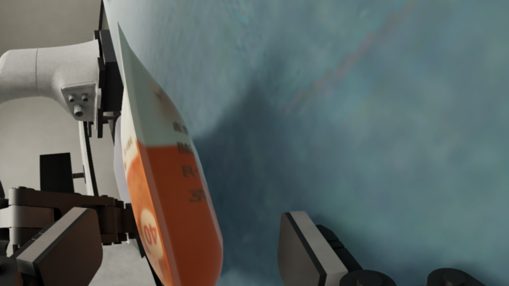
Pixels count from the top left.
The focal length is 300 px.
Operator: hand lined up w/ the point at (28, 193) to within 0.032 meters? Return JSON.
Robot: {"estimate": false}
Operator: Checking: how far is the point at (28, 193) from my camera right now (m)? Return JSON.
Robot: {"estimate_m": 0.106}
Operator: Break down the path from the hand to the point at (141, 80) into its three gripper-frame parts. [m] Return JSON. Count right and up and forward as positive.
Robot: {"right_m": -0.016, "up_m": 0.051, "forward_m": 0.013}
